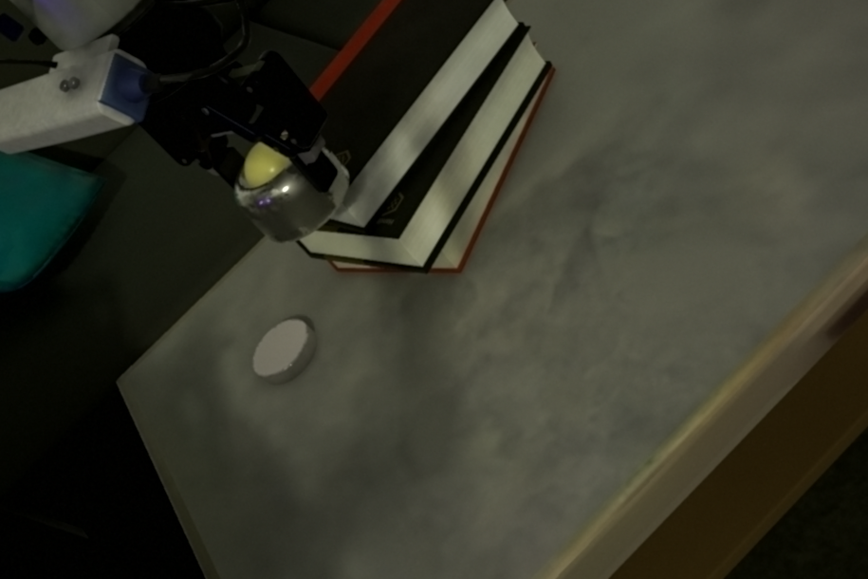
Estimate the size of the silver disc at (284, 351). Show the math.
True size ≈ 6.2 cm
Edges: (260, 376), (309, 327)
Apparent size = √((309 − 260)² + (376 − 327)²) = 69 px
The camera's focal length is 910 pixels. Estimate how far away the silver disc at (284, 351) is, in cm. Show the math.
Depth = focal length × true size / apparent size = 910 × 6.2 / 69 = 81.8 cm
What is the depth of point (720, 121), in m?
0.712
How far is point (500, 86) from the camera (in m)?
0.780
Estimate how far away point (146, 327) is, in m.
1.073
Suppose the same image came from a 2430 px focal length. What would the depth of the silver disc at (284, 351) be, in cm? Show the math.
Depth = focal length × true size / apparent size = 2430 × 6.2 / 69 = 218.3 cm
